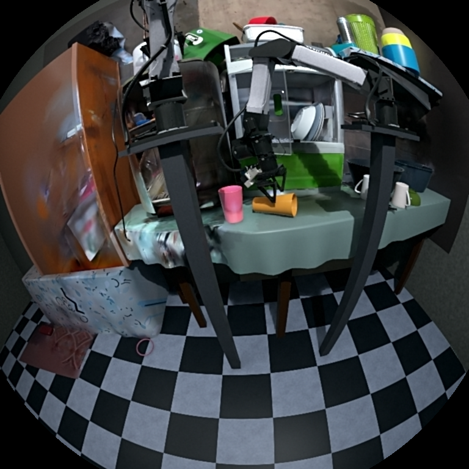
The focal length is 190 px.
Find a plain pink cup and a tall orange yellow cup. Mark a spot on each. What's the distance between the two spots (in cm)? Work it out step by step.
Plain pink cup: at (234, 204), depth ≈ 57.7 cm
Tall orange yellow cup: at (281, 206), depth ≈ 58.1 cm
Difference in the image plane ≈ 14.9 cm
Depth difference = 58.1 − 57.7 = 0.4 cm
Total distance = √(difference in the image plane² + depth difference²) = √(14.9² + 0.4²) = 14.9 cm
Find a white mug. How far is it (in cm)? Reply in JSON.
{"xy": [402, 194], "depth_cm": 53.7}
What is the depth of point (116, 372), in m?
0.834
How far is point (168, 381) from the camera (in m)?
0.824
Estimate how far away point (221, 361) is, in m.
0.943
